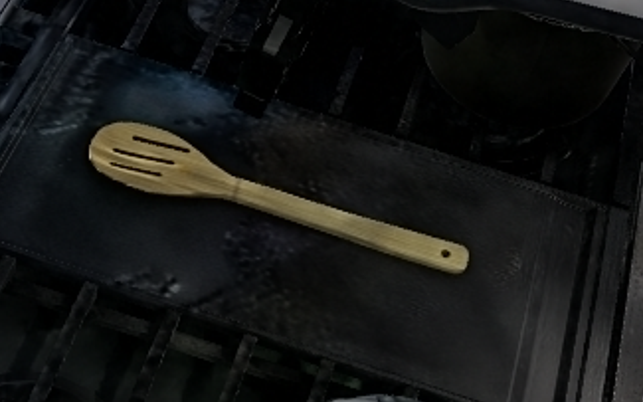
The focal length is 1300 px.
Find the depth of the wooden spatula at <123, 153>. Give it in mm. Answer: Approximately 996 mm
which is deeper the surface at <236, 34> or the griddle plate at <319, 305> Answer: The surface at <236, 34>
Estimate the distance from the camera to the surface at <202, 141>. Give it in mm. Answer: Approximately 1022 mm
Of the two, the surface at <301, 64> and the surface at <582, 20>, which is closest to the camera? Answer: The surface at <582, 20>
